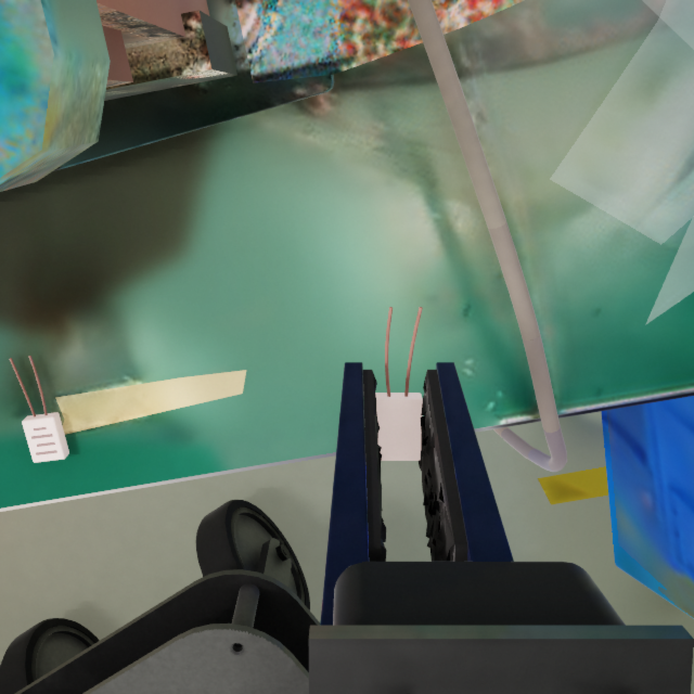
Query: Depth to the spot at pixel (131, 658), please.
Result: 80.5 centimetres
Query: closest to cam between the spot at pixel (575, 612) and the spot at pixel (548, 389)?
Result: The spot at pixel (575, 612)
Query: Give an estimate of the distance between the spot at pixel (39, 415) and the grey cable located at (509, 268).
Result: 15.0 centimetres
